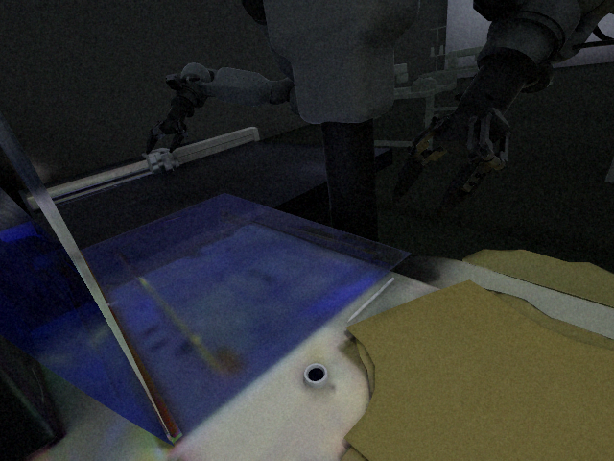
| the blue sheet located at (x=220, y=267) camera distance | 70 centimeters |
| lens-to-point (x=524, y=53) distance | 32 centimeters |
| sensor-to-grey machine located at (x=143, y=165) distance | 158 centimeters |
